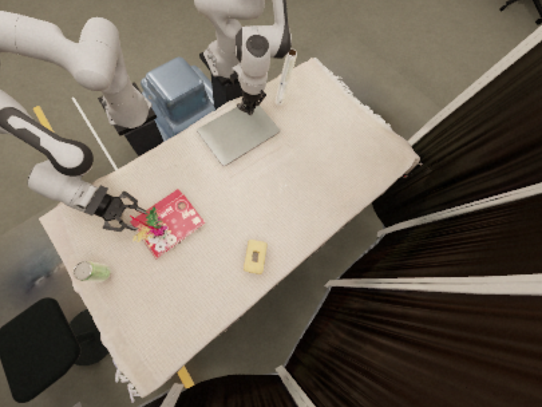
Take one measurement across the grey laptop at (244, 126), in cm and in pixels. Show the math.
Actual span ≈ 29.5 cm
Opposite edges: (210, 148), (266, 113)
Apparent span = √((266 - 210)² + (148 - 113)²) = 66 px
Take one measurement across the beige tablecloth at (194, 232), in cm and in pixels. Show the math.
Actual span ≈ 137.0 cm
Opposite edges: (89, 310), (367, 106)
Apparent span = √((367 - 89)² + (310 - 106)²) = 345 px
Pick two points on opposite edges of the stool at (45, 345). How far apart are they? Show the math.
Actual span ≈ 30.2 cm
Opposite edges: (25, 309), (63, 376)
Apparent span = √((63 - 25)² + (376 - 309)²) = 77 px
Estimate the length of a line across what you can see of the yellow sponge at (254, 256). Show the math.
Actual span ≈ 10.8 cm
Opposite edges: (252, 272), (257, 241)
Apparent span = √((257 - 252)² + (272 - 241)²) = 31 px
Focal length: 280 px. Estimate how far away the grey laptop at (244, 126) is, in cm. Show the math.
Depth = focal length · actual span / apparent span = 280 · 29.5 / 66 = 125.2 cm
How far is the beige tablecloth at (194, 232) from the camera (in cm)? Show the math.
Depth = focal length · actual span / apparent span = 280 · 137.0 / 345 = 111.2 cm
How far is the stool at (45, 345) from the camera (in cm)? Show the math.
Depth = focal length · actual span / apparent span = 280 · 30.2 / 77 = 109.8 cm
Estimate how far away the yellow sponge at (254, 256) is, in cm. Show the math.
Depth = focal length · actual span / apparent span = 280 · 10.8 / 31 = 97.5 cm
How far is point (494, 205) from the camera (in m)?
1.05
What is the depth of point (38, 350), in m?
1.09
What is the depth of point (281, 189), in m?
1.13
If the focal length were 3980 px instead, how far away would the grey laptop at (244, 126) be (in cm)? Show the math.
Depth = focal length · actual span / apparent span = 3980 · 29.5 / 66 = 1778.9 cm
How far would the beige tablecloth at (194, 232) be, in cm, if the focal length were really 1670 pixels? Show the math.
Depth = focal length · actual span / apparent span = 1670 · 137.0 / 345 = 663.2 cm
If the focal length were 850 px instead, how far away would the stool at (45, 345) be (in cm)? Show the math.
Depth = focal length · actual span / apparent span = 850 · 30.2 / 77 = 333.4 cm
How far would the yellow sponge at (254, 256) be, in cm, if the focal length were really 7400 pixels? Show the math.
Depth = focal length · actual span / apparent span = 7400 · 10.8 / 31 = 2578.1 cm
